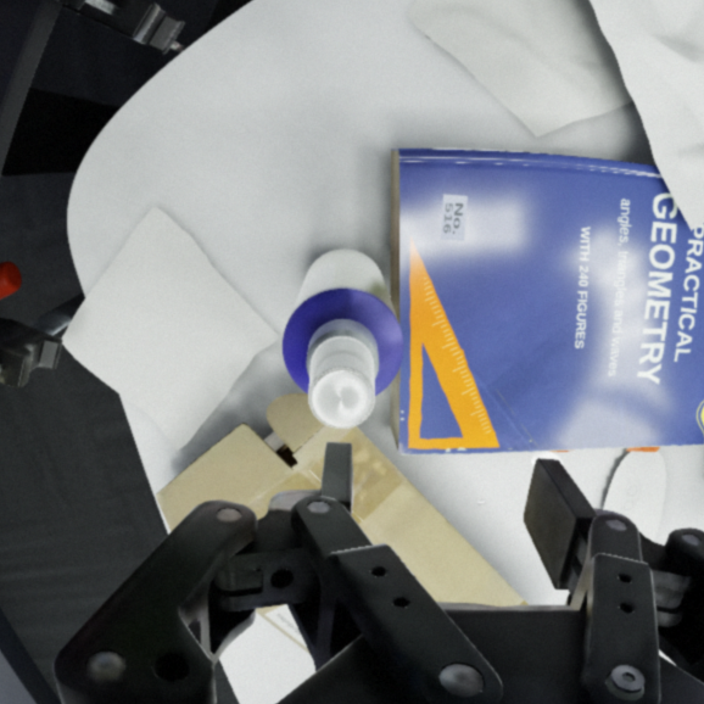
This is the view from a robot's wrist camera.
Operator: distance from camera to the blue book at pixel (563, 318) (m)? No need to be exact.
Robot: approx. 0.34 meters
Operator: Tell me whether the clear cylindrical cap at pixel (334, 400) is closer to the camera than the bottle at pixel (356, 284).
Robot: yes
Operator: Compute the depth of point (547, 585) in camera coordinates. Measure in m. No need to be exact.
Robot: approx. 0.45 meters
Operator: Measure the straight-line distance from the clear cylindrical cap at pixel (334, 400) to the blue book at pixel (563, 318). Measure in m. No need to be exact.
Robot: approx. 0.20 meters
Operator: I need to know which is nearer the camera, point (356, 82) or point (24, 212).
Robot: point (356, 82)
Operator: Determine whether point (549, 607) or point (121, 575) is closer to the camera.
Robot: point (549, 607)
Operator: Can you tell me whether point (323, 132) or point (261, 648) is closer to the camera?
Robot: point (323, 132)
